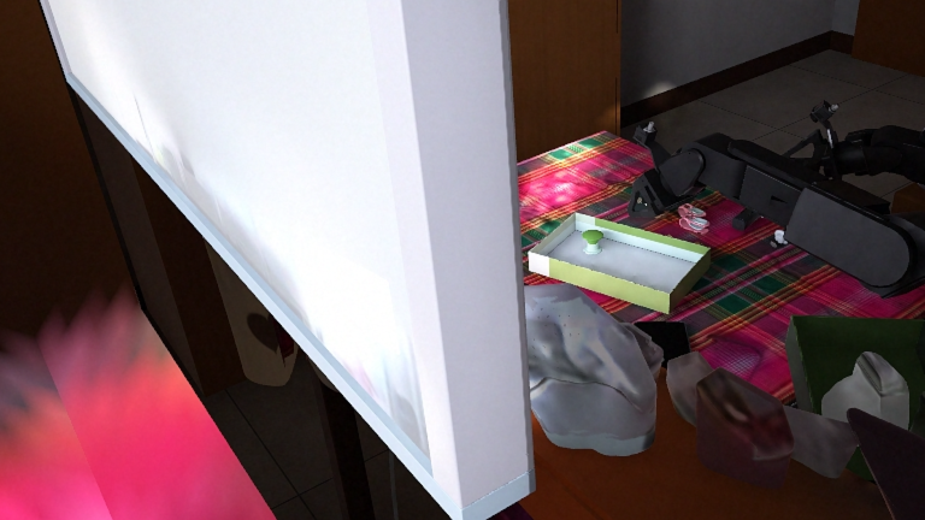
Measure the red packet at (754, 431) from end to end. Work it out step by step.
Actual size ≈ 7.8 cm
Opposite edges: (696, 412), (793, 444)
Size in the image = √((793 − 696)² + (444 − 412)²) = 102 px
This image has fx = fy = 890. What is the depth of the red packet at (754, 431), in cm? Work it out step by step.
Depth = focal length × actual size ÷ size in the image = 890 × 7.8 ÷ 102 = 68.1 cm
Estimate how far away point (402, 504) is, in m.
2.05
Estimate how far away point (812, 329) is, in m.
0.98
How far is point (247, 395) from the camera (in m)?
2.43
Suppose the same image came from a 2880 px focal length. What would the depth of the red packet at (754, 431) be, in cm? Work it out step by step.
Depth = focal length × actual size ÷ size in the image = 2880 × 7.8 ÷ 102 = 220.2 cm
